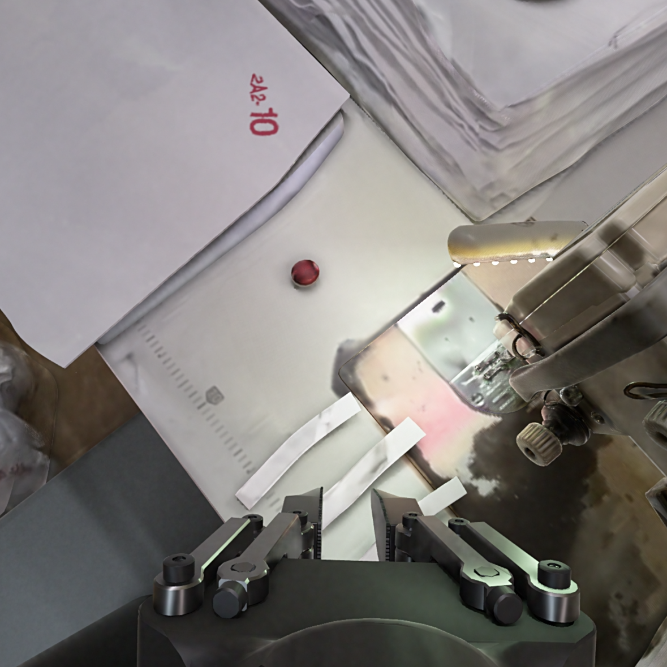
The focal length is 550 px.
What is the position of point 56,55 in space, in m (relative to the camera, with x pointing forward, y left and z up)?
(0.422, 0.211, 0.212)

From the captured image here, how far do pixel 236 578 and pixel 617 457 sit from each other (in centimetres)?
32.7

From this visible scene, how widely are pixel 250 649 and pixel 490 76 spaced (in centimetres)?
38.1

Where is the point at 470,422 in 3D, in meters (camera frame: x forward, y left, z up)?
(0.368, -0.092, -0.060)

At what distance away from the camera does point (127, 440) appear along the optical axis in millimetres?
837

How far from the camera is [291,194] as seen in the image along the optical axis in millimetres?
409

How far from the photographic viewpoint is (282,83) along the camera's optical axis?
416 mm

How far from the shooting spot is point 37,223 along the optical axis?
0.38 m

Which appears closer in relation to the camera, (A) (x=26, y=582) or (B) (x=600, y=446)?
(B) (x=600, y=446)

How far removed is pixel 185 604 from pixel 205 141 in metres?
0.36

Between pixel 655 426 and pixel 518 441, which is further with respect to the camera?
pixel 518 441

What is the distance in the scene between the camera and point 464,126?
0.39m

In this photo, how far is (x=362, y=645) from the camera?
7.9 cm

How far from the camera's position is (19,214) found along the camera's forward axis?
1.262ft

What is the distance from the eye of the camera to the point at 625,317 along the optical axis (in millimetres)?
144

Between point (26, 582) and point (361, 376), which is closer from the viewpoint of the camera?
point (361, 376)

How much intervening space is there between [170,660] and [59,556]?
824 mm
